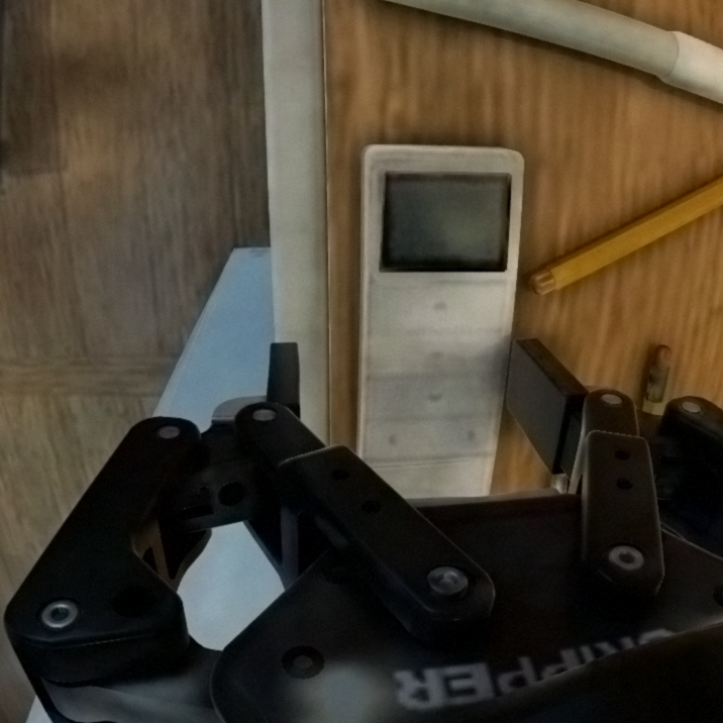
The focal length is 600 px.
How far is the white remote control located at 416,358 from me, looking through this camera?
=> Approx. 17.1cm.
Which one's nearer, the spot at 127,173 or the spot at 633,125?
=> The spot at 633,125.
The yellow pencil located at 606,253 further away than the spot at 164,694? True or false?
=> True.
Estimate depth: the spot at 167,165.
=> Approx. 84.1cm.
For this photo, is the spot at 289,0 or the spot at 676,253 closer to the camera?
=> The spot at 289,0.
Using depth, how far is the yellow pencil located at 606,253 from the white remote control located at 416,358?
=> Approx. 6.7cm.
i need the depth for the spot at 441,342
=> Approx. 17.0cm.
